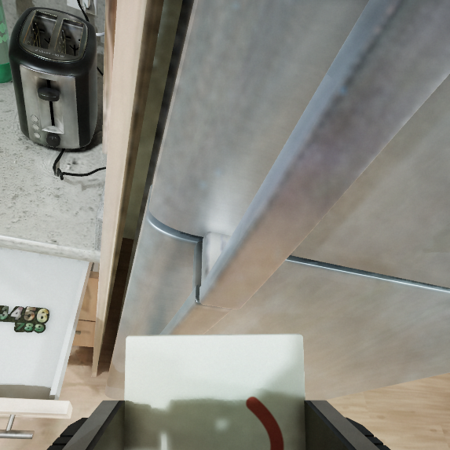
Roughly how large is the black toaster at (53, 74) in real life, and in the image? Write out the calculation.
True size ≈ 28.5 cm
Opposite edges: (53, 8), (53, 146)
Size in the image = 146 − 8 = 138 px
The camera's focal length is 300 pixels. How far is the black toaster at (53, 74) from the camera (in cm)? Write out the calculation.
Distance = focal length × true size ÷ size in the image = 300 × 28.5 ÷ 138 = 62.0 cm
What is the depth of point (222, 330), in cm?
48.2
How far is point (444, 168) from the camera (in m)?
0.200
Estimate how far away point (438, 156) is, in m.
0.193
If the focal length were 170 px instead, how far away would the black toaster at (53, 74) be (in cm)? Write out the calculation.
Distance = focal length × true size ÷ size in the image = 170 × 28.5 ÷ 138 = 35.1 cm
